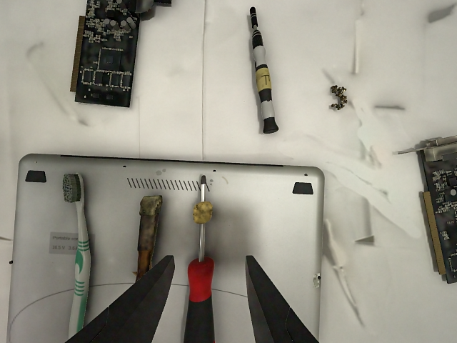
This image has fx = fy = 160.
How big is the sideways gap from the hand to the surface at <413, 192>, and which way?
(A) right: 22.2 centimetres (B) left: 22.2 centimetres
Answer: A
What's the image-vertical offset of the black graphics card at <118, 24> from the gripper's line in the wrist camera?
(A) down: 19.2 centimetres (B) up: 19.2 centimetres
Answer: B
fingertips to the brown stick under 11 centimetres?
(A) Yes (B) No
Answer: A
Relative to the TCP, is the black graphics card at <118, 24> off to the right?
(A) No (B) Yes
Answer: A
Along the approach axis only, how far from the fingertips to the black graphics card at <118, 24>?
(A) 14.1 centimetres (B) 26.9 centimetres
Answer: A
